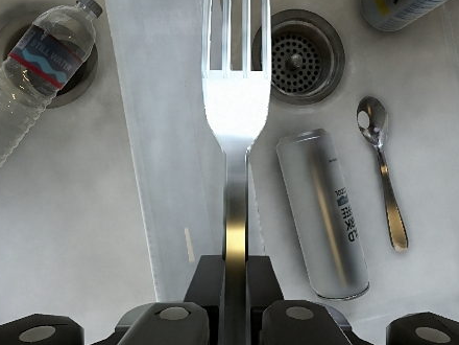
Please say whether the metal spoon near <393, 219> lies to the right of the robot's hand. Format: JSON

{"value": true}

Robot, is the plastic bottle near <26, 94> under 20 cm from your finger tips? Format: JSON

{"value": false}

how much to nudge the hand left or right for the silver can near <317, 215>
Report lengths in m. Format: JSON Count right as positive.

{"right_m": 0.076}

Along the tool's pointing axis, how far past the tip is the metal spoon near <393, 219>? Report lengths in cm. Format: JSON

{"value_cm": 26.8}

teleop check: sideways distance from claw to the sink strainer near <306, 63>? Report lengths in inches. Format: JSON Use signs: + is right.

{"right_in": 3.4}

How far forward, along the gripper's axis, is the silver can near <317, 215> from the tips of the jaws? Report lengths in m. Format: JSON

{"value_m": 0.206}

